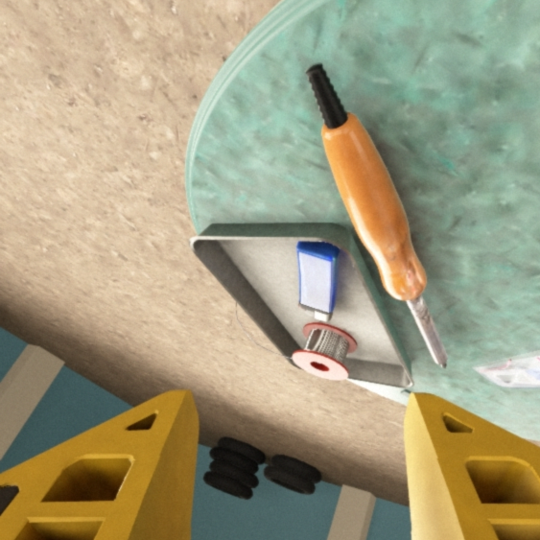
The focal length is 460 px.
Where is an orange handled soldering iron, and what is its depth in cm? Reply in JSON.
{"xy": [367, 184], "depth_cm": 19.2}
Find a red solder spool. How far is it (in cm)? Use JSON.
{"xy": [333, 353], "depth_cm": 35.1}
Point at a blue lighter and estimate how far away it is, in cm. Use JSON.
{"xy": [315, 291], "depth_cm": 29.9}
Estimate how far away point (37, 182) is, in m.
1.33
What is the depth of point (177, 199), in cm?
115.2
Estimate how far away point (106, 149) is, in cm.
108.0
